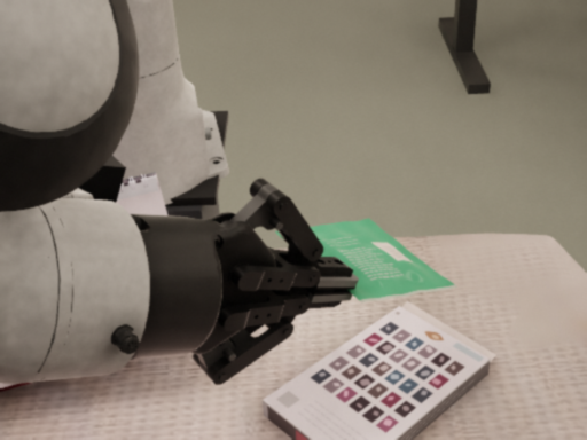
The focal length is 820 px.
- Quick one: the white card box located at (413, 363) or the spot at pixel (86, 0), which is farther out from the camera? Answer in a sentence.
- The farther one is the white card box located at (413, 363).
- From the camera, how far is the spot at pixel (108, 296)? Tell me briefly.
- Depth: 36.6cm.
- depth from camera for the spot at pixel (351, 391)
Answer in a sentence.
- The depth is 61.3cm.
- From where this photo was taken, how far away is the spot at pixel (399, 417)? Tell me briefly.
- Approximately 59.0cm.
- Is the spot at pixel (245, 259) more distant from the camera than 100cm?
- No
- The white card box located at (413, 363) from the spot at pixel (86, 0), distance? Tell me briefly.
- Just about 44.1cm.
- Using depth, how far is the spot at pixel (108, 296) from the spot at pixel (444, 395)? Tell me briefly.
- Around 32.3cm.
